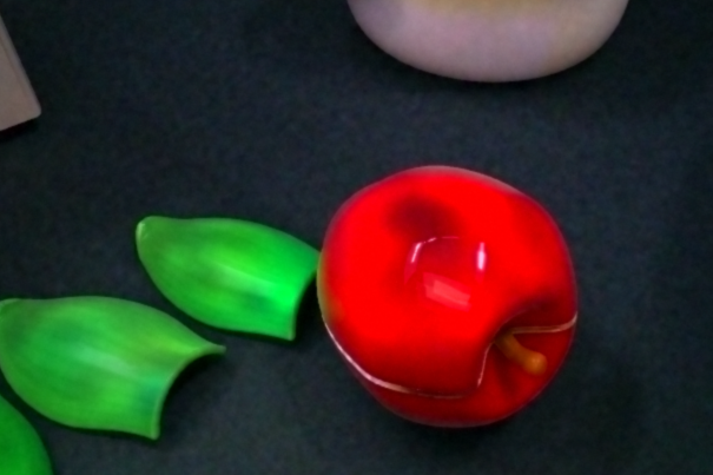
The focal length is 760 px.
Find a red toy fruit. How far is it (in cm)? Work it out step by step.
Position in the image: (475, 265)
Opposite edges: (337, 341), (539, 205)
Size in the image = sqrt((539 - 337)^2 + (341 - 205)^2) = 244 px
True size: about 4.9 cm
Distance = focal length * true size / size in the image = 760 * 4.9 / 244 = 15.3 cm
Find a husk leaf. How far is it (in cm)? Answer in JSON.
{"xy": [86, 355], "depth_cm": 17.3}
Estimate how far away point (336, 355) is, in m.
0.188
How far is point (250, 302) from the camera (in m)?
0.189
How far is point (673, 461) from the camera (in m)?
0.172
